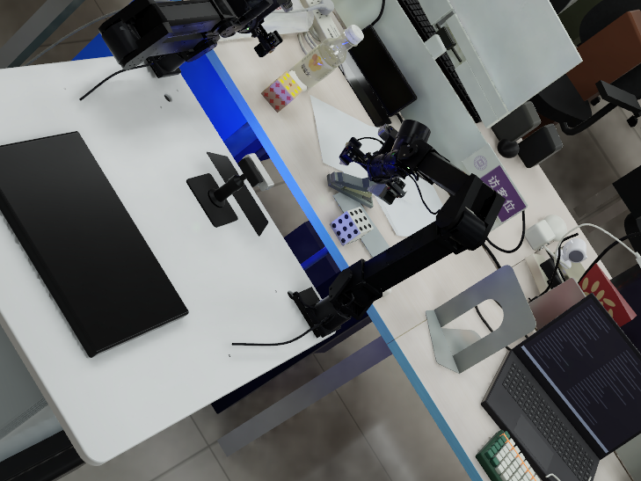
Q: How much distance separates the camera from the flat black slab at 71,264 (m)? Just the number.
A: 2.05
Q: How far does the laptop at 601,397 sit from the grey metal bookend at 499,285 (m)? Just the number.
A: 0.45
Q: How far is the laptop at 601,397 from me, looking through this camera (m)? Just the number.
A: 2.98
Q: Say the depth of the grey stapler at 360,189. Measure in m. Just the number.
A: 2.82
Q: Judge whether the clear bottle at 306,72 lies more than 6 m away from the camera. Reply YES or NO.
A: NO
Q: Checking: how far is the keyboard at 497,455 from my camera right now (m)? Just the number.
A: 2.68
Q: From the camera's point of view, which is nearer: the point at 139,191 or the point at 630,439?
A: point at 139,191
